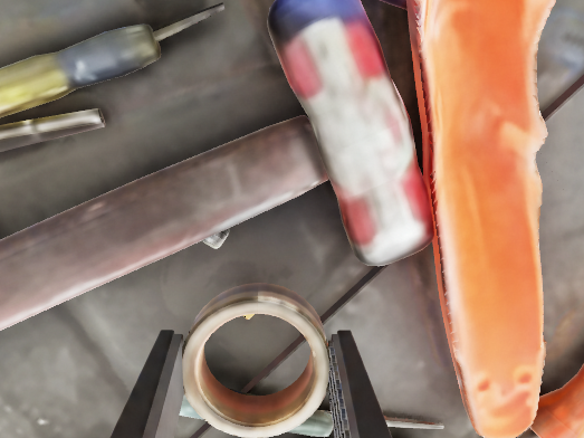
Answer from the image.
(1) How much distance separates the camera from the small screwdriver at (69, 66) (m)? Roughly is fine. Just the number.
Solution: 0.18
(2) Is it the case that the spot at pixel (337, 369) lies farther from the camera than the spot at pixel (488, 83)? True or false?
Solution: False.
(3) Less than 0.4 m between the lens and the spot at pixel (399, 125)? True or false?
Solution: True.
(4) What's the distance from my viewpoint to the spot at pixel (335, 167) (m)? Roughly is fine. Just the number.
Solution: 0.18
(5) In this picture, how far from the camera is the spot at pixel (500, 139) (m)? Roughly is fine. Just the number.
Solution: 0.19
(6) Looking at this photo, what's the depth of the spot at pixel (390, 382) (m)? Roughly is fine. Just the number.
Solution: 0.23
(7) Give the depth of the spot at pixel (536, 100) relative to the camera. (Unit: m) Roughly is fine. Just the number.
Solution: 0.18
